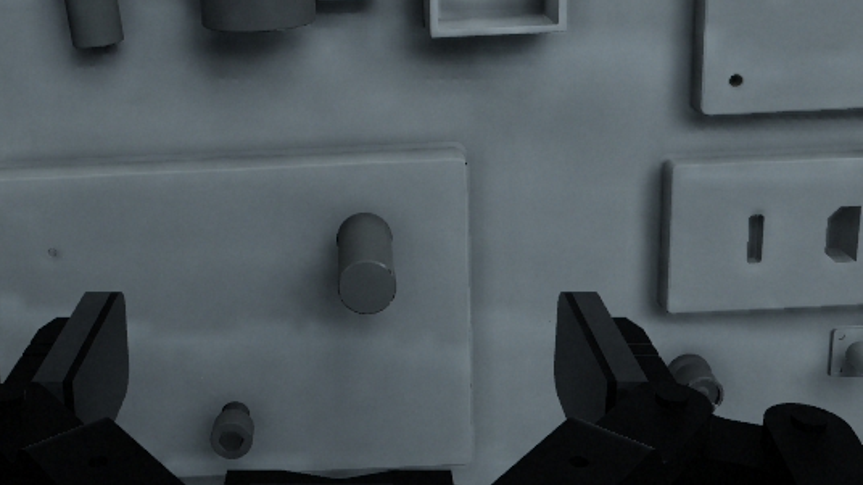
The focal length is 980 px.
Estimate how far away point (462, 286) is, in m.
0.307
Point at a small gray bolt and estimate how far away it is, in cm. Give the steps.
Position in the image: (231, 435)
Edges: (232, 401), (232, 459)
Span in pixels = 459 - 401 = 58 px
Physical span ~ 1.9 cm
Depth = focal length * physical span / span in pixels = 980 * 1.9 / 58 = 32.1 cm
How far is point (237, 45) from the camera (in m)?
0.301
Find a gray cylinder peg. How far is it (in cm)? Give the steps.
Position in the image: (367, 244)
Edges: (338, 263), (394, 263)
Span in pixels = 394 - 338 = 56 px
Physical span ~ 1.6 cm
Depth = focal length * physical span / span in pixels = 980 * 1.6 / 56 = 28.0 cm
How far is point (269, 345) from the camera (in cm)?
31.2
